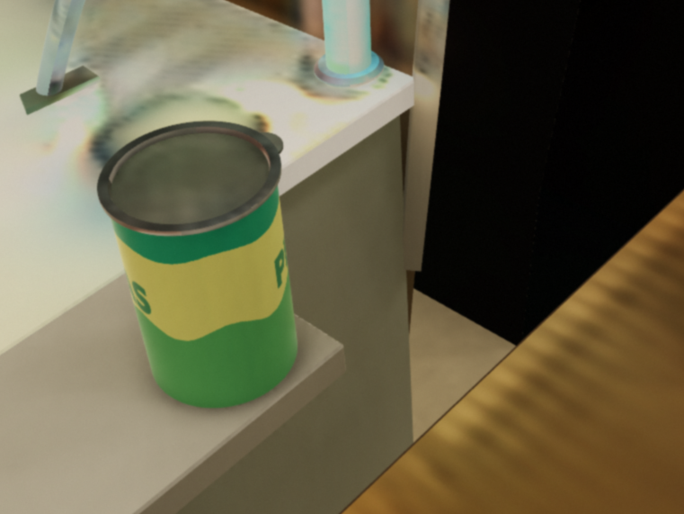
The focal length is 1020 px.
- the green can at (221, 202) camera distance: 31.3 centimetres.
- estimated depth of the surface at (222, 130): 34.1 centimetres.
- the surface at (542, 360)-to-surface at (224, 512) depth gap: 43.4 centimetres.
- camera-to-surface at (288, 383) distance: 36.3 centimetres.
